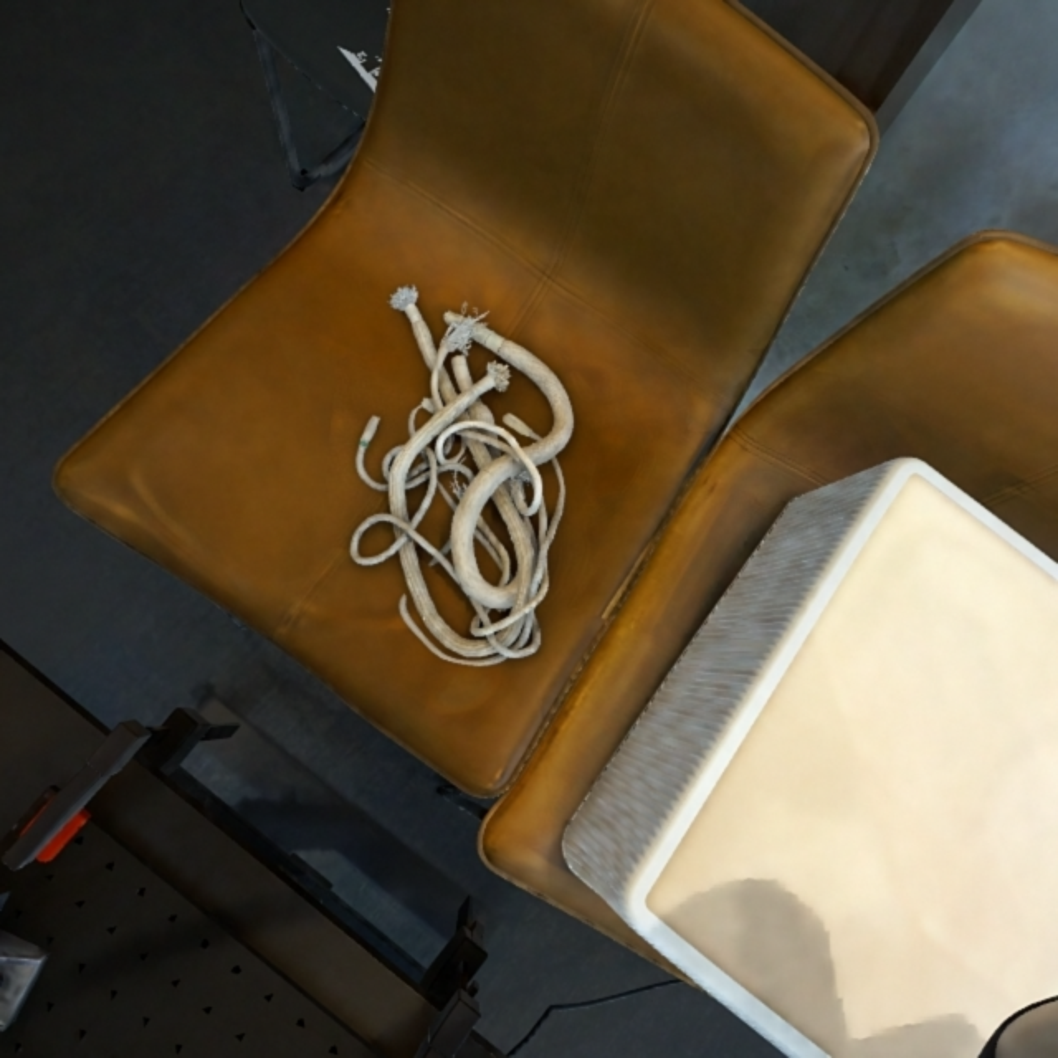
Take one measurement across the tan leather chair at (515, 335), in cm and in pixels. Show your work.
Physical size ~ 42.5 cm
Edge pixels: (327, 200), (702, 469)
Apparent size = sqrt((702 - 327)**2 + (469 - 200)**2) = 462 px
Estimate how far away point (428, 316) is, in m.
0.706
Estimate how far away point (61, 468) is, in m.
0.609
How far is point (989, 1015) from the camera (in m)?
0.442
